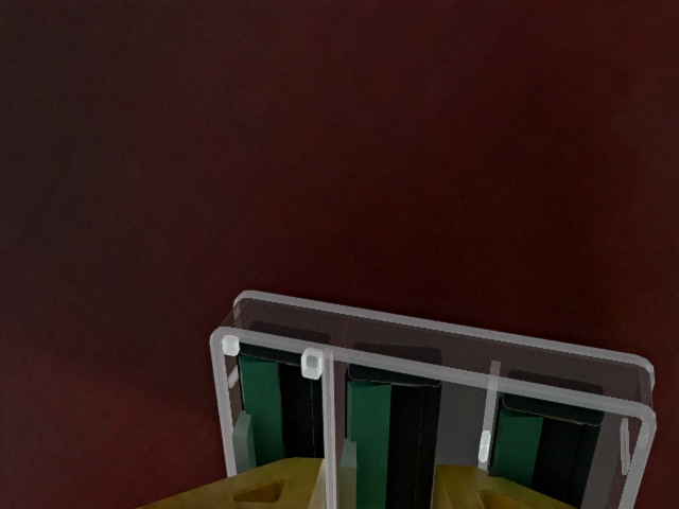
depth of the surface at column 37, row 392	4.7 in.
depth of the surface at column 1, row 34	3.3 in.
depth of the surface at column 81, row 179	3.6 in.
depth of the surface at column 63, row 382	4.5 in.
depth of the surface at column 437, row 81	2.8 in.
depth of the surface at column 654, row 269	3.0 in.
